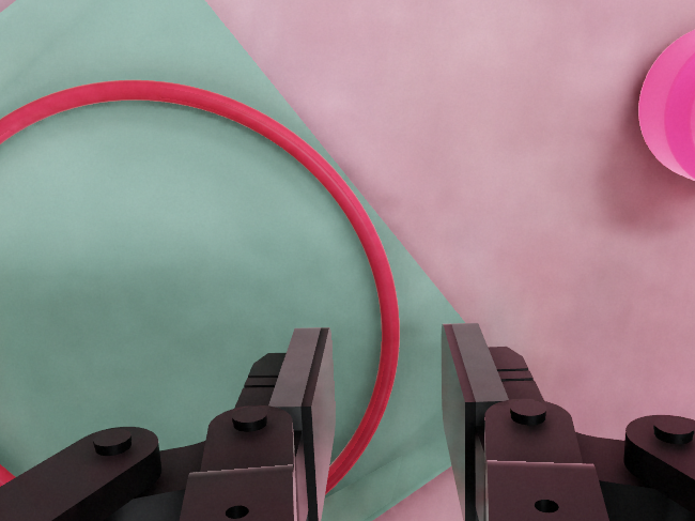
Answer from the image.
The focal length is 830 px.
Along the viewing direction, how far away is the red ring at (389, 294) (cm)? Spell it out.
nineteen centimetres
Which one is more distant from the lens: the spot at pixel (156, 519) or the spot at pixel (439, 399)?
the spot at pixel (439, 399)
From the camera, how far is the spot at pixel (230, 194) (cm)? Spell it out.
nineteen centimetres
